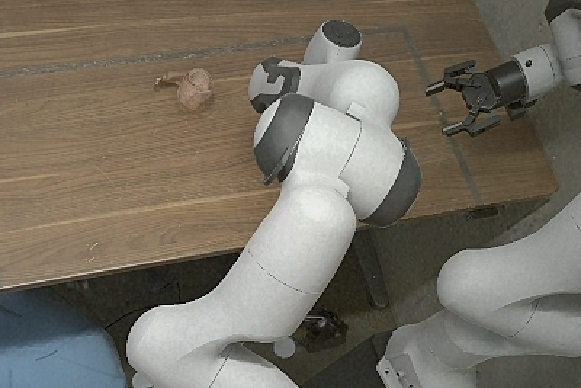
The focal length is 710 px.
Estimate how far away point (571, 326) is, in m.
1.05
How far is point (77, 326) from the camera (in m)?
1.75
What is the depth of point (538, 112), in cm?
165.8
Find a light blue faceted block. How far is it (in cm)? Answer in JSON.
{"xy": [9, 356], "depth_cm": 169.4}
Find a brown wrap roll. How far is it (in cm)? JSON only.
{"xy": [192, 99], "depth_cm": 147.4}
